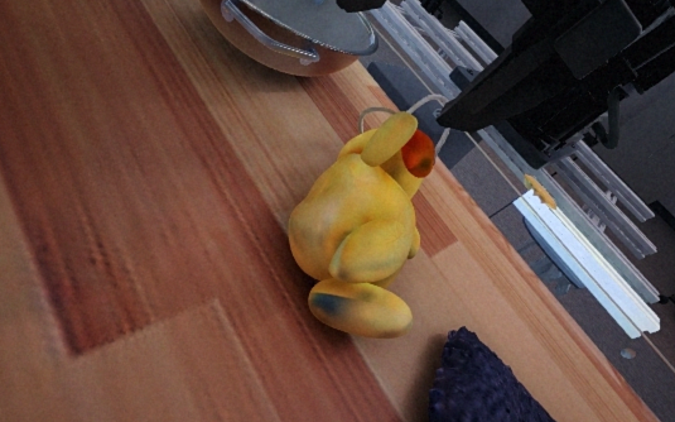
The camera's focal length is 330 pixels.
I want to know how far the yellow plush toy at 356,196 is from pixel 569,149. Give it in centimeters. 41.6 cm
Which of pixel 288,52 or pixel 203,239 is the shorter distance from the camera? pixel 203,239
Please estimate how far pixel 1,296 lies from pixel 203,239. Give it in centimeters. 4.0 cm
distance from camera to the yellow plush toy at 356,196? Give it in centimeters. 9.3 cm
What's the camera depth reading for pixel 569,149? Give it in centimeters. 39.6 cm
